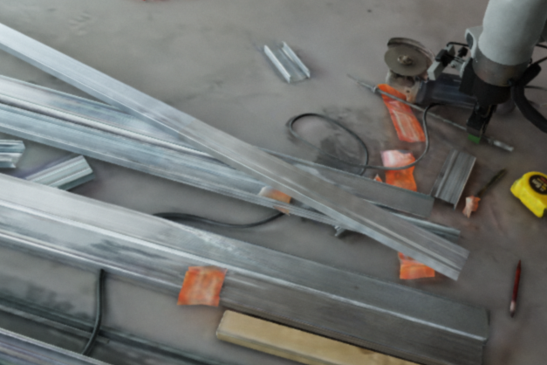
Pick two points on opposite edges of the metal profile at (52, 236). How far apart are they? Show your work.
Real size: about 5.1 cm
Endpoints: (48, 254), (57, 221)
Size in pixels = sqrt((57 - 48)^2 + (254 - 221)^2) = 34 px
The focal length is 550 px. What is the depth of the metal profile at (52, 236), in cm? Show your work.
Depth = focal length * real size / size in pixels = 550 * 5.1 / 34 = 82.5 cm
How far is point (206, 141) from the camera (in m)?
0.922
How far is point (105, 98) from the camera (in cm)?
99.1
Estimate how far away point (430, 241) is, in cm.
80.6
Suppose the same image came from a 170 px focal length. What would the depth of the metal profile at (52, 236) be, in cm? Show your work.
Depth = focal length * real size / size in pixels = 170 * 5.1 / 34 = 25.5 cm
